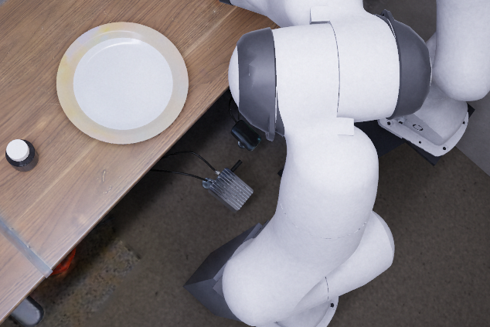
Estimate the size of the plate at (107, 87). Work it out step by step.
True size ≈ 26.2 cm
Edge pixels: (56, 82), (188, 82)
Apparent size = 188 - 56 = 132 px
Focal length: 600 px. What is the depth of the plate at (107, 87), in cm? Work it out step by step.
Depth = focal length · true size / apparent size = 600 · 26.2 / 132 = 119.1 cm
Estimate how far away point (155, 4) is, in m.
1.308
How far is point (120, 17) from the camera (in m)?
1.285
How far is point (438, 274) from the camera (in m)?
2.129
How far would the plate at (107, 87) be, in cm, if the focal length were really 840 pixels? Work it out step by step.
Depth = focal length · true size / apparent size = 840 · 26.2 / 132 = 166.7 cm
